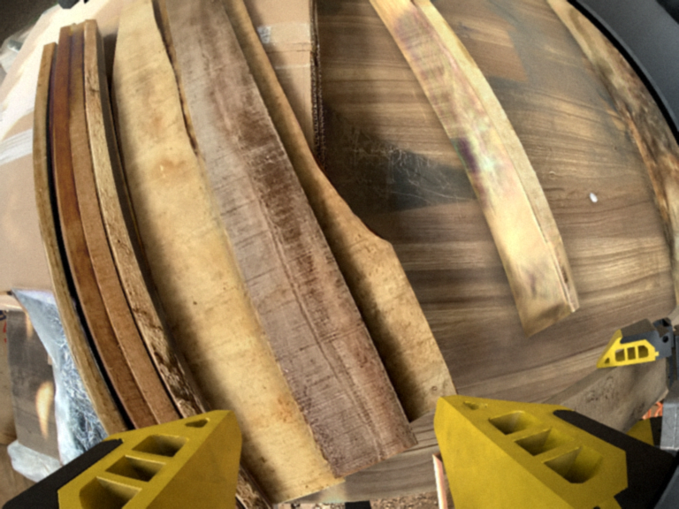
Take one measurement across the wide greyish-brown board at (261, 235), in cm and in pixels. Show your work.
Actual span ≈ 7.0 cm
Endpoints: (230, 249), (313, 213)
Span in pixels = √((313 - 230)² + (249 - 213)²) = 90 px
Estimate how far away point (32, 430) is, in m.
0.298
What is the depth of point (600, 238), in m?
0.402
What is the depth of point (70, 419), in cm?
24.6
